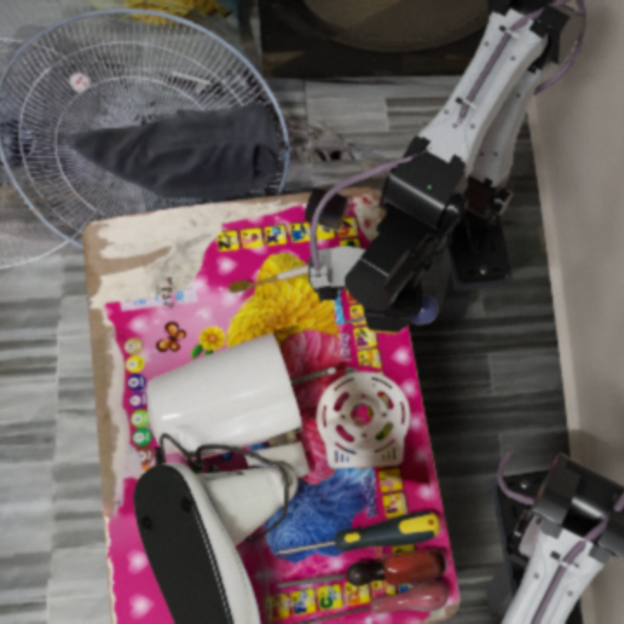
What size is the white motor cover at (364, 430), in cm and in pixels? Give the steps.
Actual size ≈ 12.7 cm
Endpoints: (364, 370), (364, 467)
Apparent size = 467 - 370 = 97 px
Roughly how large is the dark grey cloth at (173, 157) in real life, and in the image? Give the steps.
Actual size ≈ 28.4 cm
Endpoints: (95, 164), (278, 148)
Apparent size = √((278 - 95)² + (164 - 148)²) = 184 px
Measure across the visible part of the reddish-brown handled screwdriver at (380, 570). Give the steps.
Actual size ≈ 11.8 cm
Endpoints: (346, 575), (445, 562)
Apparent size = √((445 - 346)² + (575 - 562)²) = 100 px
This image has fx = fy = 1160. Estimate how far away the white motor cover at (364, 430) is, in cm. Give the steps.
Depth = focal length × actual size / apparent size = 1160 × 12.7 / 97 = 151.9 cm
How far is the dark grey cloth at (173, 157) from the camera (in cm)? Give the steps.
Depth = focal length × actual size / apparent size = 1160 × 28.4 / 184 = 179.0 cm
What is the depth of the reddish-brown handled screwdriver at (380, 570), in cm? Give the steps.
Depth = focal length × actual size / apparent size = 1160 × 11.8 / 100 = 136.9 cm
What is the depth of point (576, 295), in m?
1.84
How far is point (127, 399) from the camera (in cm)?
145.3
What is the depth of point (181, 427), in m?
1.35
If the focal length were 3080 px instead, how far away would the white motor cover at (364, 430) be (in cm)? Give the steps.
Depth = focal length × actual size / apparent size = 3080 × 12.7 / 97 = 403.3 cm
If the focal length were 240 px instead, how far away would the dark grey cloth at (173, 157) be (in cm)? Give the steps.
Depth = focal length × actual size / apparent size = 240 × 28.4 / 184 = 37.0 cm
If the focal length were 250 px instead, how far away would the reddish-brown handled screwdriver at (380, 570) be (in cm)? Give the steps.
Depth = focal length × actual size / apparent size = 250 × 11.8 / 100 = 29.5 cm
